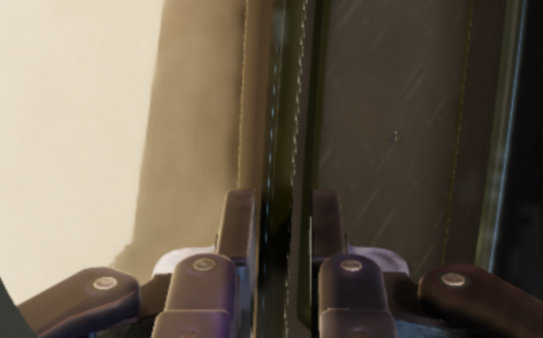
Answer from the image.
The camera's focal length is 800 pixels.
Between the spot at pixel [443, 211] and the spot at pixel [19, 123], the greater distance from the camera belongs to the spot at pixel [443, 211].
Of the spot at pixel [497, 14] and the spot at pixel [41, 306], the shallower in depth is the spot at pixel [41, 306].
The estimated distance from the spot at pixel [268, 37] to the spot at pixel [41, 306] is 9.2 cm.
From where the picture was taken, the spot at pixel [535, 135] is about 28.4 cm away.
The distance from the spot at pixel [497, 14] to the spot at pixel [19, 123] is 17.0 cm.
